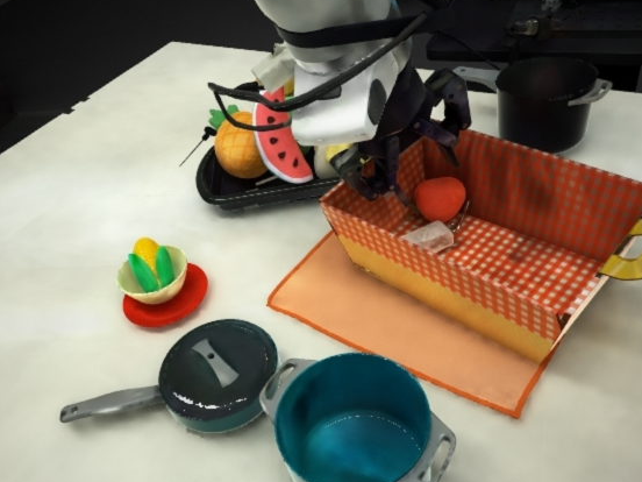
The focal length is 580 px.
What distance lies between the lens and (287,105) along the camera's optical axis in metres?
0.44

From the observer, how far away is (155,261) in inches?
25.02

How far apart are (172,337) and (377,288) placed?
0.22m

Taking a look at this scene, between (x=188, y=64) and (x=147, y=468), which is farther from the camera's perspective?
(x=188, y=64)

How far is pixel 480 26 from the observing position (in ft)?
3.36

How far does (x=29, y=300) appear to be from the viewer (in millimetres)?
697

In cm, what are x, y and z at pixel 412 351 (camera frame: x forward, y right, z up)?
(55.4, 8.6, -10.4)

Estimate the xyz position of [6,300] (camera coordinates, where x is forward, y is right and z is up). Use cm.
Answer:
(70.4, -38.7, -7.4)

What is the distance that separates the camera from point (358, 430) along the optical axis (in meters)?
0.50

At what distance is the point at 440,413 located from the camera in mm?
505

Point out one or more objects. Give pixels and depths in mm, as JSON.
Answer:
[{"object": "dark teal frying pan", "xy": [141, 395], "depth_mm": 537}, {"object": "red toy fruit", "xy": [448, 199], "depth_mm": 633}, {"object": "orange cloth napkin", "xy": [320, 276], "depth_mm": 648}, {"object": "cookware", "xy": [202, 389], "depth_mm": 513}, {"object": "teal pot", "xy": [370, 413], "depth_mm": 511}]

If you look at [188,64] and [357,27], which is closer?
[357,27]

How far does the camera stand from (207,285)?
65.4 centimetres

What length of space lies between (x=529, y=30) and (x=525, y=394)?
36.1cm

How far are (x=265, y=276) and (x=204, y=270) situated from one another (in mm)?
79

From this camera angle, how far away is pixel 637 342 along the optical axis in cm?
52.8

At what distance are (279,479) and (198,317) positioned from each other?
214 mm

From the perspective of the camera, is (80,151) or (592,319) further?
(80,151)
